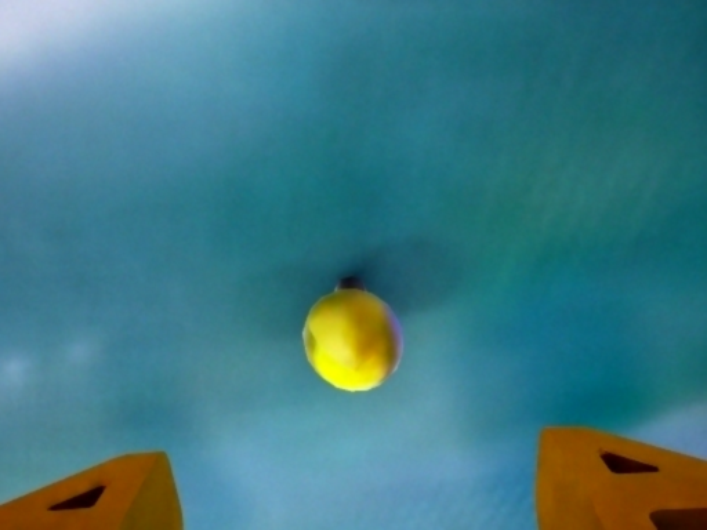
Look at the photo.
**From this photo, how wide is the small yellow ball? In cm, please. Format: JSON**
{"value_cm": 2.1}

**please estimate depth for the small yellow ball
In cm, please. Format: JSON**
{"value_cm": 15.0}

